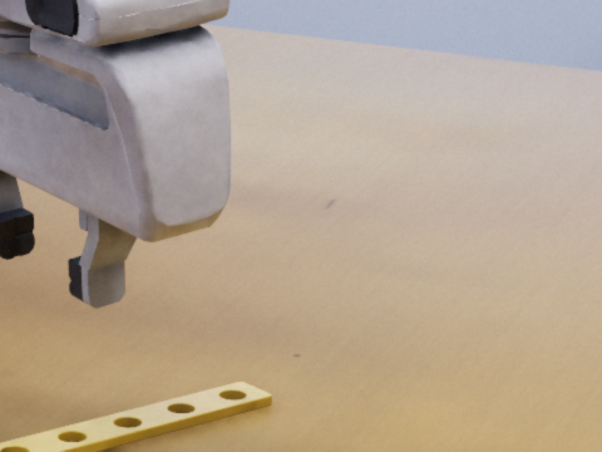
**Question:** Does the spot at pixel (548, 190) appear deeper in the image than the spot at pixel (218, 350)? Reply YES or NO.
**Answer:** YES.

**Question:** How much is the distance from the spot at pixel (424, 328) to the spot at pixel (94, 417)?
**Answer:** About 8.3 inches.

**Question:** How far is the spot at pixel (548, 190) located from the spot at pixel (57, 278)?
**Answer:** About 13.9 inches.

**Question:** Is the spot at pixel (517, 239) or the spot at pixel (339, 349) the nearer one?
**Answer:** The spot at pixel (339, 349).

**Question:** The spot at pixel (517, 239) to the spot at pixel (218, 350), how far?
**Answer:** About 10.4 inches.

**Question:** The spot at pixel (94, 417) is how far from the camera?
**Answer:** About 41.2 inches.

